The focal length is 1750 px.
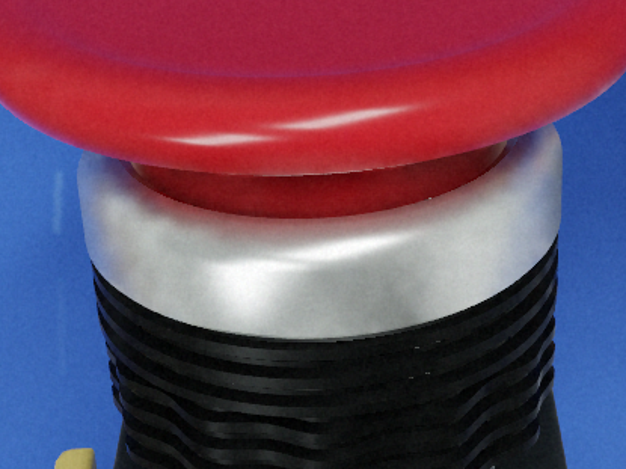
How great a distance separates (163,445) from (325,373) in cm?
1.4

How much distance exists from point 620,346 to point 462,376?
9.5 cm

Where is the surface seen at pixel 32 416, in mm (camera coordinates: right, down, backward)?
(-31, 20, -196)

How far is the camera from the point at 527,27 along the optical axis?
0.09 m

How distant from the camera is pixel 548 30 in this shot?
9.0 cm

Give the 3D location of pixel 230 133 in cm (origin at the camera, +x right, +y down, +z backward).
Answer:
(-0.4, -0.5, -8.5)

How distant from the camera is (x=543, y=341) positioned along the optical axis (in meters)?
0.11

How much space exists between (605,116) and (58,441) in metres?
0.07

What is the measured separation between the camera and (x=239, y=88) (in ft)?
0.28

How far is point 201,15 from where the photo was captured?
95 millimetres

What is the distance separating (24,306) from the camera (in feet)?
0.63

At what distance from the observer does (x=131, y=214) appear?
9.9cm

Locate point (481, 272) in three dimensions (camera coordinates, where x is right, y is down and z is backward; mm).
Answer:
(9, 2, -98)

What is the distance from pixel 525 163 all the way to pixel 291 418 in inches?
0.78

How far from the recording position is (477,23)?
92 mm

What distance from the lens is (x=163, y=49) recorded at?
0.300 ft
